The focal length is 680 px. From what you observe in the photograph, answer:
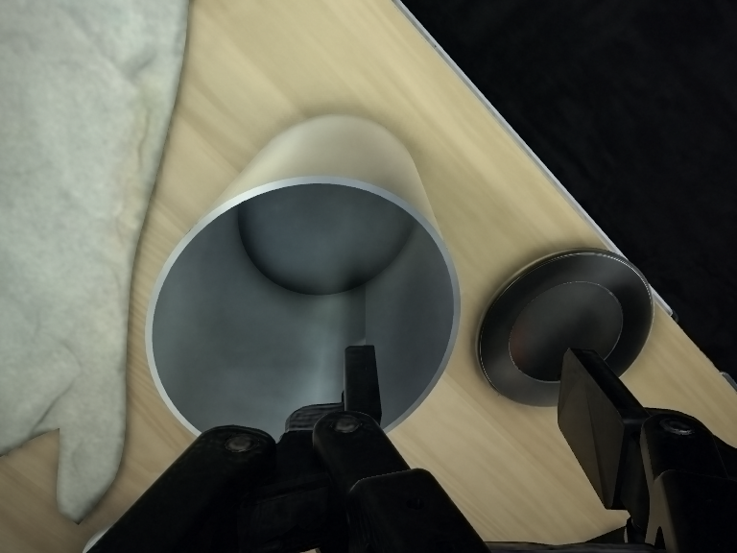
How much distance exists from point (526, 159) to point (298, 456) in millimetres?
247

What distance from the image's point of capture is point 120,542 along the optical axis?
8.9 cm

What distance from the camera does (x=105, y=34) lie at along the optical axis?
30.8 cm

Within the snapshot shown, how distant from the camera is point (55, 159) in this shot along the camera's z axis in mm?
326

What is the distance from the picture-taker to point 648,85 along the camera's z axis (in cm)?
115.8

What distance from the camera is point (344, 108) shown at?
1.061ft

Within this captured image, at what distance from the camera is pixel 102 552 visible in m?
0.087

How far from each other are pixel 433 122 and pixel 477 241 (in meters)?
0.065

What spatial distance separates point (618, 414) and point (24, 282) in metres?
0.311

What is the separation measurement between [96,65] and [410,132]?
0.149 m

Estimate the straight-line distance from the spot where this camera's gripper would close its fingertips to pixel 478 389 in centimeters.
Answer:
21.1

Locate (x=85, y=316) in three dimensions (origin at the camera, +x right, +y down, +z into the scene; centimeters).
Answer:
(-14.7, 2.1, 35.2)

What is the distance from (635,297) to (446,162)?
120 millimetres

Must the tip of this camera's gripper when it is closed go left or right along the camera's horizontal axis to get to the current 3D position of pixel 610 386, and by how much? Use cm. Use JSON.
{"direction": "right", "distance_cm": 2.7}

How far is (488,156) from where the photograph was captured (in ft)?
1.090

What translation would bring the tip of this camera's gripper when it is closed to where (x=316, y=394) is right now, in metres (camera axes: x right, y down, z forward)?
(-0.043, 0.019, 0.081)

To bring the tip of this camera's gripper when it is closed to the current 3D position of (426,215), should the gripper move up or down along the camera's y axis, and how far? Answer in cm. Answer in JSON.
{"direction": "up", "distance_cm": 4.2}

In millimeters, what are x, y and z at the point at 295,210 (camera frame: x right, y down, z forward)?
(-36, -32, 334)

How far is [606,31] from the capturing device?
3.701 feet

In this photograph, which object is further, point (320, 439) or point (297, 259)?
point (297, 259)

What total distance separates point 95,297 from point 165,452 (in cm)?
9.9

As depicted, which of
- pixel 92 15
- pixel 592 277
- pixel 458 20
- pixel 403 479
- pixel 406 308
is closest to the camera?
pixel 403 479

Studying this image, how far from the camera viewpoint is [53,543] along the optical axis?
0.402m

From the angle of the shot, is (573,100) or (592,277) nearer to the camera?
(592,277)

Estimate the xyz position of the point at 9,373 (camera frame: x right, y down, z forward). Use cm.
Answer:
(-19.3, 5.2, 36.2)

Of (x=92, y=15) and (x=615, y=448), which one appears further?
(x=92, y=15)

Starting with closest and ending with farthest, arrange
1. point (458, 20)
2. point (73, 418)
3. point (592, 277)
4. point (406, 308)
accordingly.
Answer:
1. point (406, 308)
2. point (592, 277)
3. point (73, 418)
4. point (458, 20)
